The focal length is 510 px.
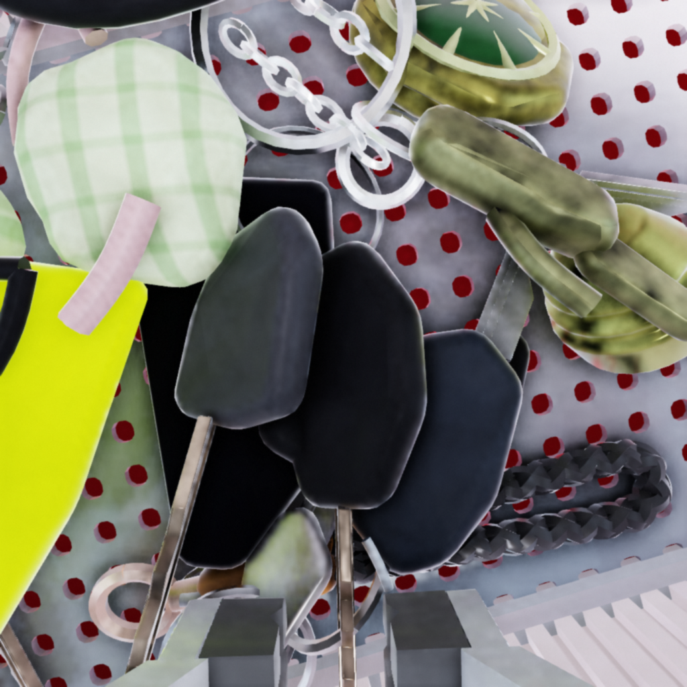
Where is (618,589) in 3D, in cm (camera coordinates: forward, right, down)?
(10.3, 5.6, 5.0)

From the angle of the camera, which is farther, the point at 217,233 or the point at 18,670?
the point at 18,670

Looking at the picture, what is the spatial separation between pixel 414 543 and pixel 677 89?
0.103 meters

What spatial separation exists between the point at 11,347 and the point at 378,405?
48 millimetres

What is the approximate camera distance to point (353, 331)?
77 mm

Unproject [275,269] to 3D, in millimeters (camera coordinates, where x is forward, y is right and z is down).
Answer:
(70, -9, -10)

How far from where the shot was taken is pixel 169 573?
75 millimetres

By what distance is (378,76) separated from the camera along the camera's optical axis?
85 millimetres

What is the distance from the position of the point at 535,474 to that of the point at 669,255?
0.045m

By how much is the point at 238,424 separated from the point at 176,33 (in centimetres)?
7.8

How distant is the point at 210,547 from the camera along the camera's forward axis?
0.090 m

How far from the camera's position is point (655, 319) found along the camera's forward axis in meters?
0.071

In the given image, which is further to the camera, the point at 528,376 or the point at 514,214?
the point at 528,376

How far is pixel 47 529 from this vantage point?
75 mm

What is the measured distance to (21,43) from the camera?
7.4cm

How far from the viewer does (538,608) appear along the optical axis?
104 millimetres

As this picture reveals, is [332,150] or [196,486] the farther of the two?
[332,150]
